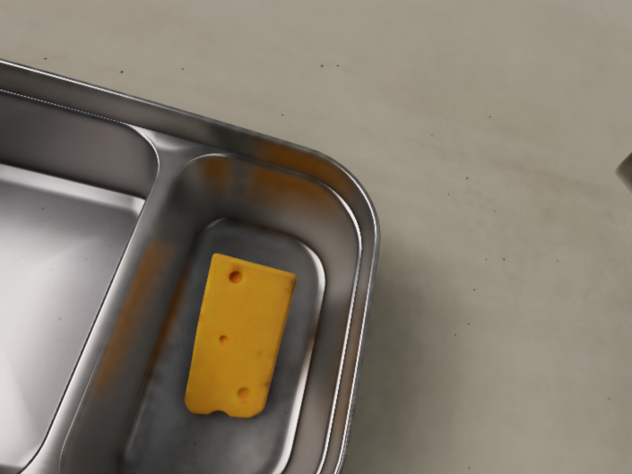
Input: Looking at this photo, what's the depth of the yellow cheese at pixel (246, 374), in centimeters?
Output: 20.6 cm
Input: In this photo, does point (203, 32) lie less than 70 cm from the point the shot was taken from? (yes/no)
Output: yes
Input: Am I right that point (99, 74) is closer to the camera than point (386, 357), or not? (yes/no)
Output: no
